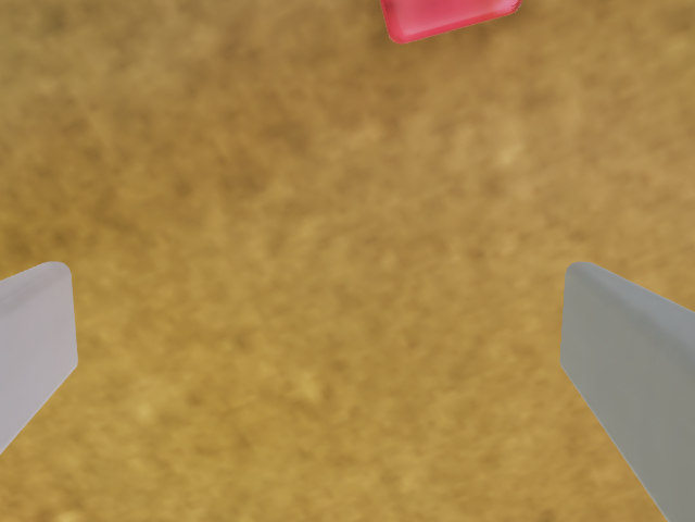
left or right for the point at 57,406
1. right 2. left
2.
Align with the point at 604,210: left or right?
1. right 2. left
1.
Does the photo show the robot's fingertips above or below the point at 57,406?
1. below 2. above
2.
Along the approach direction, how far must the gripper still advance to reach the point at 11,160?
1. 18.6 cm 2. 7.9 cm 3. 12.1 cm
3.
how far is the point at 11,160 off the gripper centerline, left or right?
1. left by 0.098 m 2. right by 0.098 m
1.
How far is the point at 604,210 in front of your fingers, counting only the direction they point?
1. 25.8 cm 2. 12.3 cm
2.
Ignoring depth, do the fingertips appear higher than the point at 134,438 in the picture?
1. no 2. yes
2.
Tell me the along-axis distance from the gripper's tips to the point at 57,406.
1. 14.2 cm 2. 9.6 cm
1.
